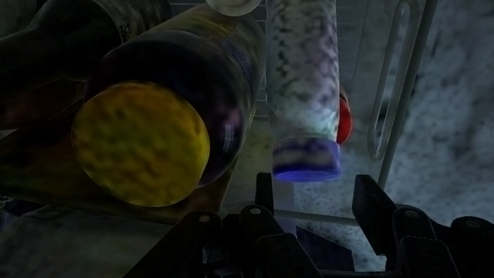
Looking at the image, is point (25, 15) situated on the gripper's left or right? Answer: left
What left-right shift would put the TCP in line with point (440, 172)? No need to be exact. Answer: right by 14 cm
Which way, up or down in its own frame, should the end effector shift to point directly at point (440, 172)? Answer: down
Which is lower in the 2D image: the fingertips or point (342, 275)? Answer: point (342, 275)
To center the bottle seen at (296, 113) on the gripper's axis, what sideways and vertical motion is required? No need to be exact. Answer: left by 1 cm; up by 4 cm
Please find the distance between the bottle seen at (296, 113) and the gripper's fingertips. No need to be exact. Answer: approximately 4 cm
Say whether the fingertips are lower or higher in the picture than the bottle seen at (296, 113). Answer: lower
